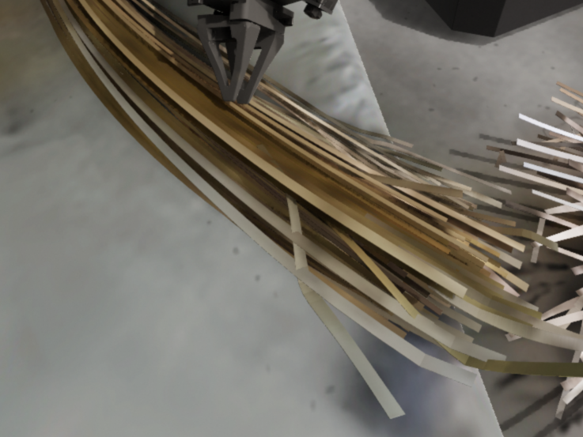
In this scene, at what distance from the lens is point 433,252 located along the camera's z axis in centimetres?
38.9

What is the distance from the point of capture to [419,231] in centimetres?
41.1

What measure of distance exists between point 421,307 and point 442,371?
6.9cm

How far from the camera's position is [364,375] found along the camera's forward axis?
305mm

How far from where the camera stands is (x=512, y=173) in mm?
714

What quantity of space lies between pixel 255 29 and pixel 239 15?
21 mm

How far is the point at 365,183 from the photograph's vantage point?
0.457 m

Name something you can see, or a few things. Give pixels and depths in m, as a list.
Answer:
- bamboo strip (344, 176): 0.430 m

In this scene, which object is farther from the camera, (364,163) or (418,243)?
(364,163)

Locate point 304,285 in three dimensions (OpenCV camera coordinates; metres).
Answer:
(0.009, 0.052, 0.364)

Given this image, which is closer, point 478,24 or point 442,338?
point 442,338

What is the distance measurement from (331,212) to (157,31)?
40.9 cm

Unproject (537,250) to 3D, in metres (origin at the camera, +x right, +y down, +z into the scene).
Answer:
(0.348, 0.044, 0.674)

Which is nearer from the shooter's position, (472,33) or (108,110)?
(108,110)

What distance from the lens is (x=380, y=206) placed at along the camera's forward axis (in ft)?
1.419

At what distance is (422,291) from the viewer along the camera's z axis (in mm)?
368

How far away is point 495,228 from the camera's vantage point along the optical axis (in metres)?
0.456

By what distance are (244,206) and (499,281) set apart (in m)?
0.244
